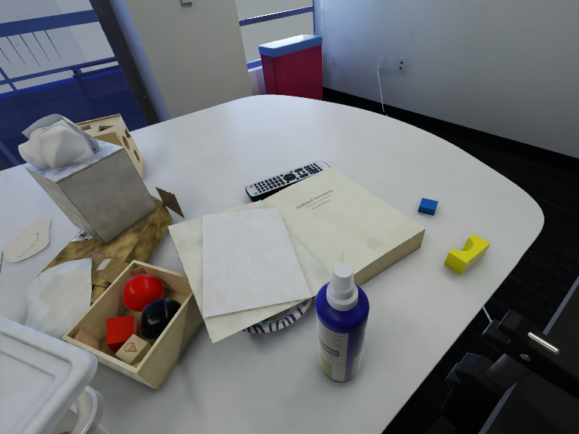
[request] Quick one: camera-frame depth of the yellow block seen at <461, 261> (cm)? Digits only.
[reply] 40.1
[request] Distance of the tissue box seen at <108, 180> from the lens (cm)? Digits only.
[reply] 44.6
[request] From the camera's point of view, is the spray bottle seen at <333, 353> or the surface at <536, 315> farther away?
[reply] surface at <536, 315>
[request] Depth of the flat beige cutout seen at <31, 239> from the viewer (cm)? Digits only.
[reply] 58.8
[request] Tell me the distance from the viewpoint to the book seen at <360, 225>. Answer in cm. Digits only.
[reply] 45.5
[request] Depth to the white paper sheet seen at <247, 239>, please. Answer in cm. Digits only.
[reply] 44.4
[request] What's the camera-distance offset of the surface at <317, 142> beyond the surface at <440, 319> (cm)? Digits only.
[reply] 42.4
